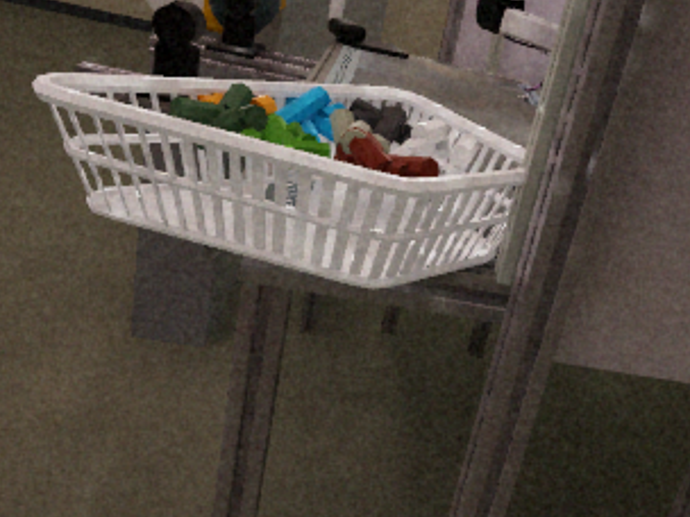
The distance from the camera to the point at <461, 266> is 611 millimeters.
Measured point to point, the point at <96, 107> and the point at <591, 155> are 347 millimeters apart.
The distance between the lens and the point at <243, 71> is 1303 millimeters.
